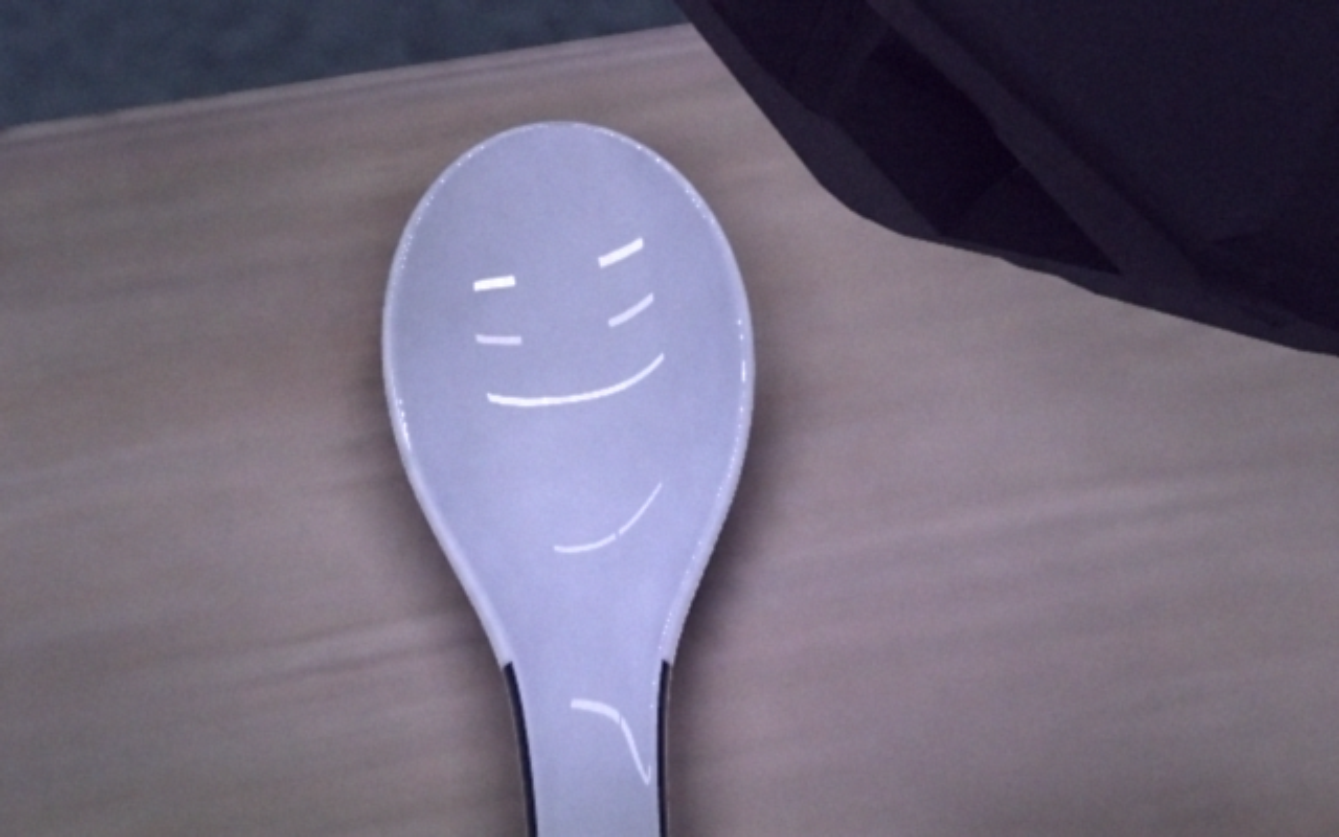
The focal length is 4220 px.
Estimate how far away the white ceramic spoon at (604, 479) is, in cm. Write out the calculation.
Real span: about 3.6 cm
Edges: (408, 479), (738, 479)
Apparent span = 738 - 408 = 330 px
Distance from the camera = focal length * real span / apparent span = 4220 * 3.6 / 330 = 46.0 cm
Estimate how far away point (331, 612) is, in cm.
45.9
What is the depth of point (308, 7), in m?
1.363
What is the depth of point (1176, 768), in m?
0.454
